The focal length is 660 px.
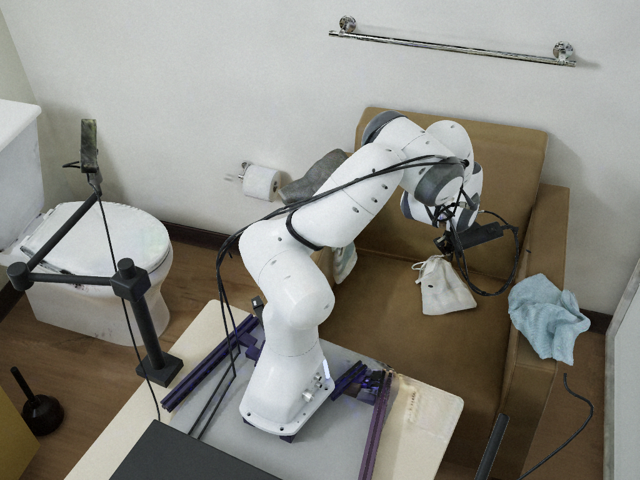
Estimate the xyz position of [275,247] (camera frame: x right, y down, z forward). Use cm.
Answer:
(-8.2, 1.3, 121.5)

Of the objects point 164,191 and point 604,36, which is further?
point 164,191

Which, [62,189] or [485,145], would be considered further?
[62,189]

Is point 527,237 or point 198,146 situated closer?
point 527,237

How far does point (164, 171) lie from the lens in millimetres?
2637

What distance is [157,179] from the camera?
2685 mm

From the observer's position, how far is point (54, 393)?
2.382 m

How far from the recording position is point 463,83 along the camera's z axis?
1.968 meters

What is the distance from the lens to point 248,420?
139.3 cm

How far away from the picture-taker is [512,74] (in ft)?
6.234

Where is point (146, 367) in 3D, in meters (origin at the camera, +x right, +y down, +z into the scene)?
(-0.399, 0.294, 1.522)

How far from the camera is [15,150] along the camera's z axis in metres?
2.222

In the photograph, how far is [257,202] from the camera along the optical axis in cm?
259.6

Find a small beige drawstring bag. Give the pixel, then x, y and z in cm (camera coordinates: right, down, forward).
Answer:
(453, 298), at (40.0, 17.5, 198.2)

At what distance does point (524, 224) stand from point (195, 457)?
1206mm

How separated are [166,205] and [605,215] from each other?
1697mm

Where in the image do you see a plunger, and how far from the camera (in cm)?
[45,414], 222.8 cm

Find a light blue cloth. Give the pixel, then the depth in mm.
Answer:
[554,324], 1619 mm

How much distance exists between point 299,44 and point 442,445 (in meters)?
1.271

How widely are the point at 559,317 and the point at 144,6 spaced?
1.571 meters
